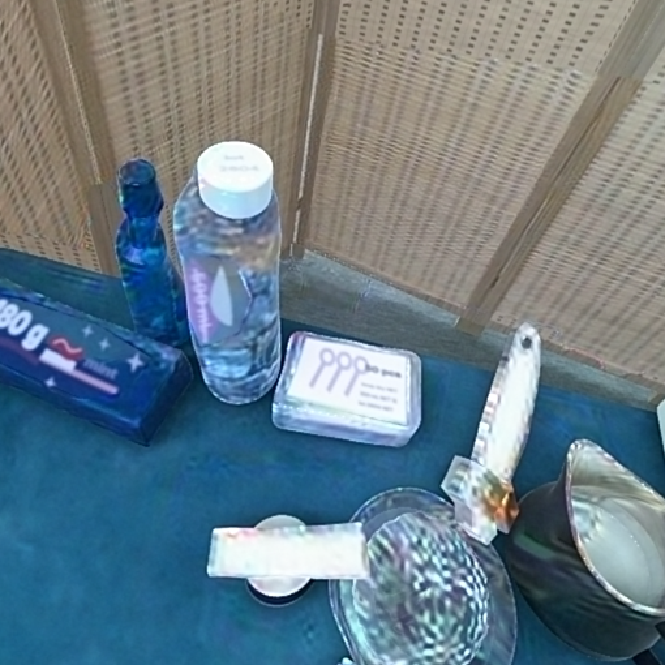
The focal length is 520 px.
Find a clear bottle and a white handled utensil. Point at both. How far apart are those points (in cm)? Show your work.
Clear bottle: at (243, 312), depth ≈ 27.6 cm
White handled utensil: at (473, 500), depth ≈ 29.5 cm
Difference in the image plane ≈ 16.6 cm
Depth difference = 29.5 - 27.6 = 1.9 cm
Total distance = √(difference in the image plane² + depth difference²) = √(16.6² + 1.9²) = 16.7 cm
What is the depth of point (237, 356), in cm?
30.2
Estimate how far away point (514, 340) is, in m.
0.347
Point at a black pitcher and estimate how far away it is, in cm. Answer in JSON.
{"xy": [612, 582], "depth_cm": 30.0}
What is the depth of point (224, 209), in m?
0.223
